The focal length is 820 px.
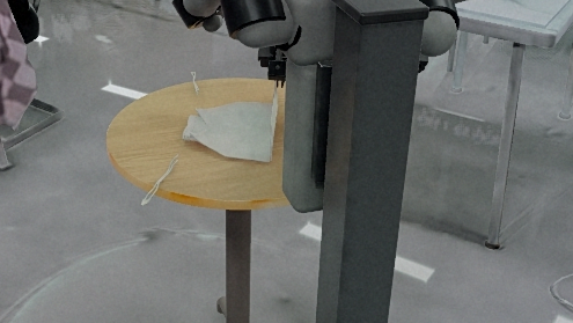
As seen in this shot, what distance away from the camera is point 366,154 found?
1.275m

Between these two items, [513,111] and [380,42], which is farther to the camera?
[513,111]

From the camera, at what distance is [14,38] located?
289.5cm

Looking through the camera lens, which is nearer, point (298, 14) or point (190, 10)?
point (298, 14)

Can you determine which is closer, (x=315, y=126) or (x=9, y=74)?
(x=315, y=126)

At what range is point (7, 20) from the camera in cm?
287.7

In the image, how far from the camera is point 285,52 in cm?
134.7

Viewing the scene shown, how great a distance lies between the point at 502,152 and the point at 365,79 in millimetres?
1523

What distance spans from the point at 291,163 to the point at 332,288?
0.751 ft

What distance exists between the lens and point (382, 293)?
4.702ft

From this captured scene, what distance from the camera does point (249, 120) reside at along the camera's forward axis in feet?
6.301

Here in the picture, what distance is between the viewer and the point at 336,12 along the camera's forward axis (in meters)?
1.243

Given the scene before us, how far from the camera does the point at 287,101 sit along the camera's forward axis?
1413mm

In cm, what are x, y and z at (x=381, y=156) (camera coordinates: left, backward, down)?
(-14.9, -128.7, -0.7)

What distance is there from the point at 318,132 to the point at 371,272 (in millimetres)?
255

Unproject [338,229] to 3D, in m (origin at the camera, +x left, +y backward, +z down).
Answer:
(-0.086, -1.362, 0.113)

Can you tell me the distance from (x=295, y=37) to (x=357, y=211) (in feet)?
0.969

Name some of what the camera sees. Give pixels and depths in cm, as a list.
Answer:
- cream cloth drawstring bag (210, 129): 188.5 cm
- white table (497, 29): 242.9 cm
